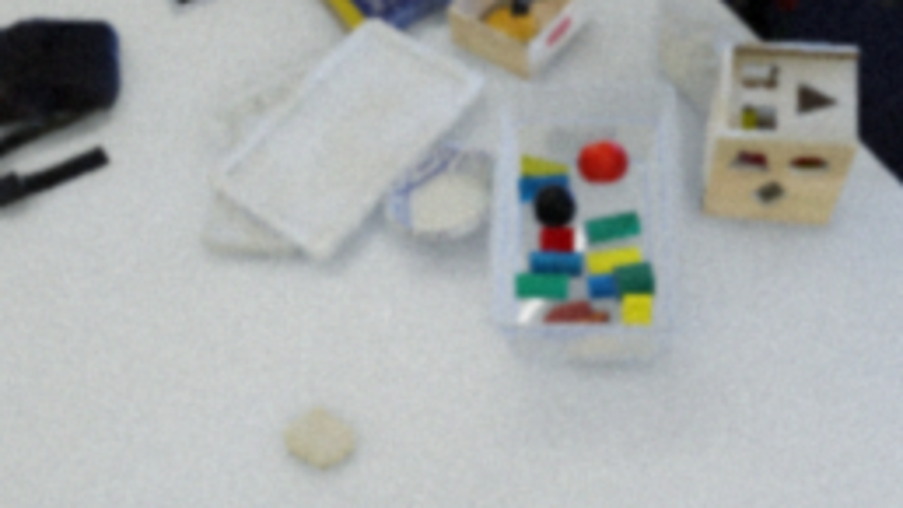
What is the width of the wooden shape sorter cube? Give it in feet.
Something like 0.5 feet.
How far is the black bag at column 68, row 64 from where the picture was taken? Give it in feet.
About 4.6 feet.
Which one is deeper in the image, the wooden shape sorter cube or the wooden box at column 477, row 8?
The wooden box, by depth.
